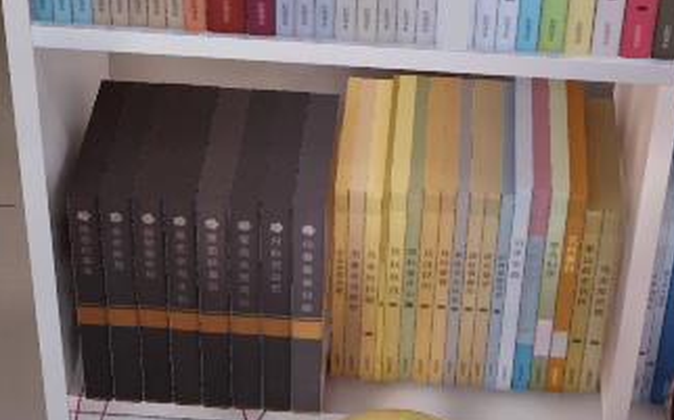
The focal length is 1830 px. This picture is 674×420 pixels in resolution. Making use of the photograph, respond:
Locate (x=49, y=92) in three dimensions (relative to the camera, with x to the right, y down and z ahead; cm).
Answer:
(-23.2, -9.4, 147.3)

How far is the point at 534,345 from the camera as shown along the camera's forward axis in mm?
1618

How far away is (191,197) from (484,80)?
314 millimetres

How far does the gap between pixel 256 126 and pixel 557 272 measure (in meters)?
0.287

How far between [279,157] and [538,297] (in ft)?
0.855

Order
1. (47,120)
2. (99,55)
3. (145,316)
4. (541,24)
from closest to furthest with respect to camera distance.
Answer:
(541,24) < (47,120) < (145,316) < (99,55)

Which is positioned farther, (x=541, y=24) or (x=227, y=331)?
(x=227, y=331)

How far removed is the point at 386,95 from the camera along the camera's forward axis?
163.2 centimetres

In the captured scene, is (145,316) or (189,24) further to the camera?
(145,316)

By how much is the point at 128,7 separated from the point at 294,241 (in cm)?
24.8

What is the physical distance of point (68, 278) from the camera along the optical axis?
160.4 cm

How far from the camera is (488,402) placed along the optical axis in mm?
1641

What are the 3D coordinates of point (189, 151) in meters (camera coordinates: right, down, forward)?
(-0.124, -0.049, 1.536)

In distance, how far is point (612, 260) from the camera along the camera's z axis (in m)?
1.550

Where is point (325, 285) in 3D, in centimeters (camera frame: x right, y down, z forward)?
(-1.0, 6.5, 156.7)

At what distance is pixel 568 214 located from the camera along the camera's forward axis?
1522mm

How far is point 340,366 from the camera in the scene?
1653 millimetres

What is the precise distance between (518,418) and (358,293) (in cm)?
18.5

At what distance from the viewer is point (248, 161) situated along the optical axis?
1.526 metres

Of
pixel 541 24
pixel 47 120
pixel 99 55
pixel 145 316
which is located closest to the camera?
pixel 541 24

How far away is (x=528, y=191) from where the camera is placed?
4.950 ft

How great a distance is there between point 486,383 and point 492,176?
220 mm

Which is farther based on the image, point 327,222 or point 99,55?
point 99,55
